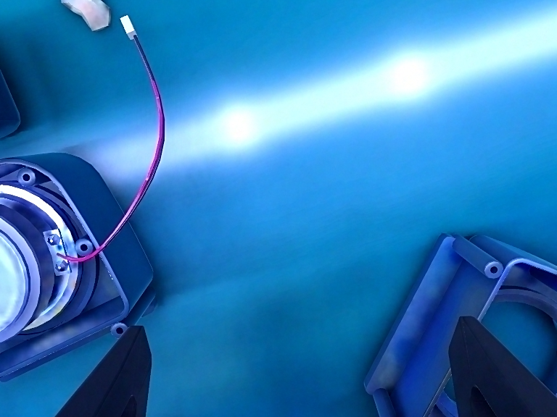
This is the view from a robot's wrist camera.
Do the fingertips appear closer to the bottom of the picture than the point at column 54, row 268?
yes
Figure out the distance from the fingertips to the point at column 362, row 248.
7.4cm
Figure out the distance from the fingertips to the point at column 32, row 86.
13.0cm
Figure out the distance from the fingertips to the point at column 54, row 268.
8.7cm
